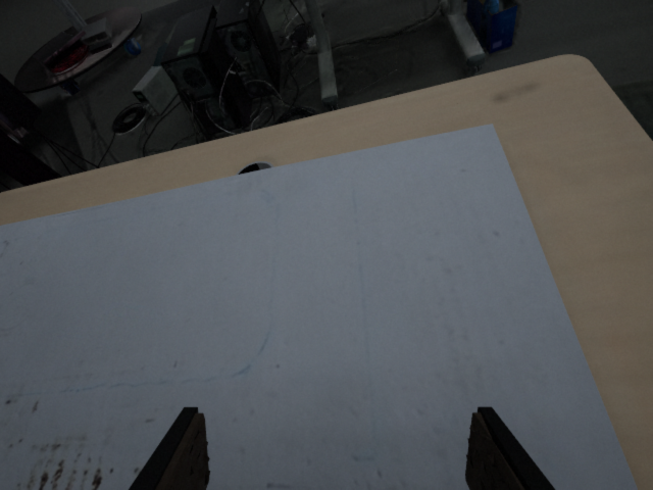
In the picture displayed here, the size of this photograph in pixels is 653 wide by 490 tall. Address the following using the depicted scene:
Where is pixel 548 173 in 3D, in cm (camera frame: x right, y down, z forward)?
(18.4, -6.0, 28.6)

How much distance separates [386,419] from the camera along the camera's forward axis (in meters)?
0.206

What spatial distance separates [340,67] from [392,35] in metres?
0.293

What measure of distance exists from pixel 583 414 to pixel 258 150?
1.210 feet

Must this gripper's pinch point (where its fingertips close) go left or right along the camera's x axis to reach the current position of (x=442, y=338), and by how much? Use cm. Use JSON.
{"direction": "right", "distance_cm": 7.1}

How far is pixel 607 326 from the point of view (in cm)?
21.7

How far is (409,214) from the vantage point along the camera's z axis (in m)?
0.279

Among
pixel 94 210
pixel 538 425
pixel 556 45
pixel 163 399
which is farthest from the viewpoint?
pixel 556 45

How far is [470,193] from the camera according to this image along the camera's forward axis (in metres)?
0.274

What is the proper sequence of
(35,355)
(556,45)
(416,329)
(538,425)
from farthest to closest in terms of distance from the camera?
(556,45) → (35,355) → (416,329) → (538,425)

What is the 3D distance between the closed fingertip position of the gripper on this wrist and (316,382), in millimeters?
127

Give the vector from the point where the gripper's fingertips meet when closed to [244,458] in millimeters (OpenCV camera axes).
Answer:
(-55, 72, 111)

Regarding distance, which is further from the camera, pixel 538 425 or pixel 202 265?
pixel 202 265

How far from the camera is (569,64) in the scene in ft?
1.131

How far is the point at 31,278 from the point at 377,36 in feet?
5.728

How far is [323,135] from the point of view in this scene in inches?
15.28

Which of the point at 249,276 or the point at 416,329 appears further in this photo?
the point at 249,276

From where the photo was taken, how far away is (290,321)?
0.844 feet

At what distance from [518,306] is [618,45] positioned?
1525 millimetres

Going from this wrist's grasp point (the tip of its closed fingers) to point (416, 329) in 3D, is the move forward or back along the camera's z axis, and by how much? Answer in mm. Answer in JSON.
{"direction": "forward", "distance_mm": 124}

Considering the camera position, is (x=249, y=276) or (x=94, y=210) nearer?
(x=249, y=276)

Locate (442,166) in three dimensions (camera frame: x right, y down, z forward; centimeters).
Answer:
(9.9, -6.7, 29.5)

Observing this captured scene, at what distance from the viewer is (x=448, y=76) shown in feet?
4.473

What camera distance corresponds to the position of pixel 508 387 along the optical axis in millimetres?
198

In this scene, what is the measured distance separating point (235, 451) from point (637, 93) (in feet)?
4.802

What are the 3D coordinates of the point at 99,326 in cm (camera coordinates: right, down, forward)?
(-20.0, 7.1, 30.4)

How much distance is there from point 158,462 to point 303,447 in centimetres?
14.8
